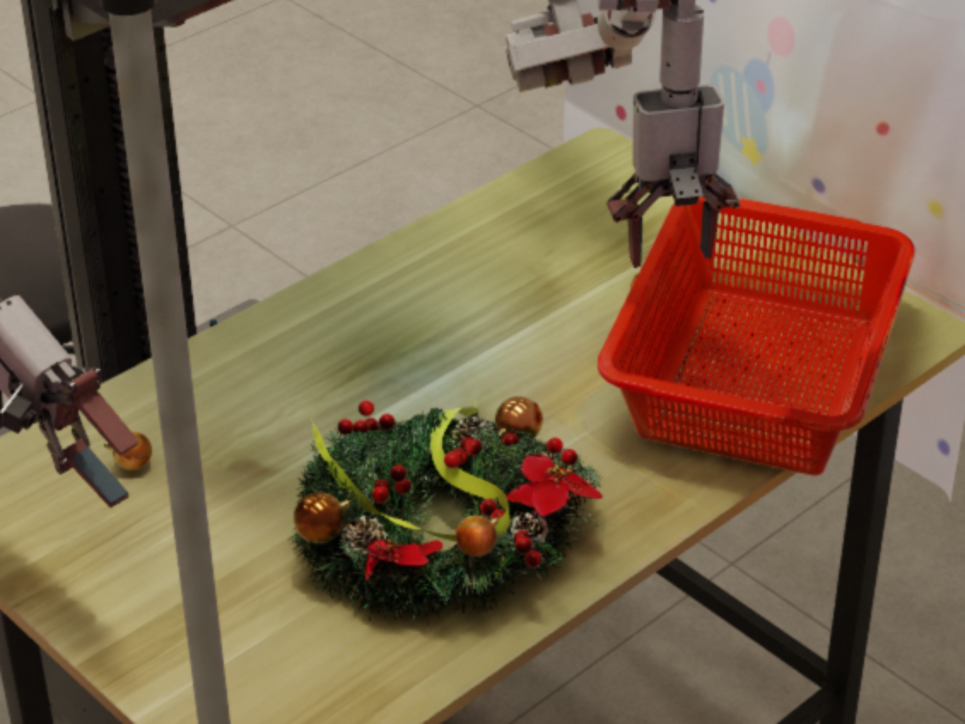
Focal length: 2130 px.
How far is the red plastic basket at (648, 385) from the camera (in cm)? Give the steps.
Real size: about 27.8 cm
Opposite edges: (630, 290), (879, 368)
Size in pixels = sqrt((879 - 630)^2 + (368 - 290)^2) = 261 px
Depth = focal length * real size / size in pixels = 2130 * 27.8 / 261 = 226.9 cm
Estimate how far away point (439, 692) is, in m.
1.952
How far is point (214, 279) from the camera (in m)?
3.702
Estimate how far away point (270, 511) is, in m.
2.143
